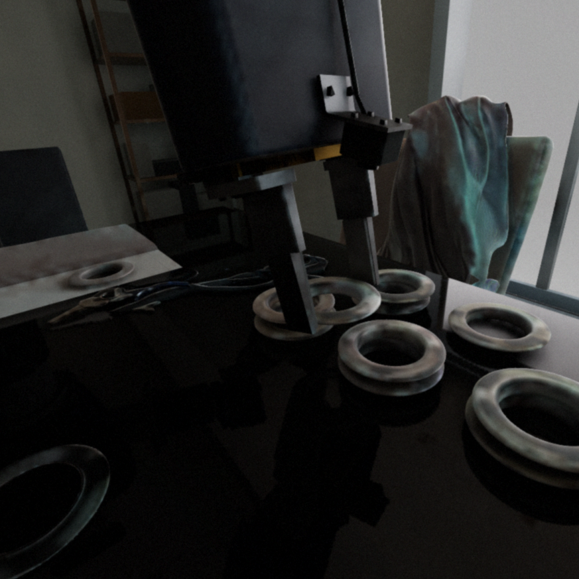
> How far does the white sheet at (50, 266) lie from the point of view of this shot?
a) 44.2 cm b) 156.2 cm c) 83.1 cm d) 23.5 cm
a
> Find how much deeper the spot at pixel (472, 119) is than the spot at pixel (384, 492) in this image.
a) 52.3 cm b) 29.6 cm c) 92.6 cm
a
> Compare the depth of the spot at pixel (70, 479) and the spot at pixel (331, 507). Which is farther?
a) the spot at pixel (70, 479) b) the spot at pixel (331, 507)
a
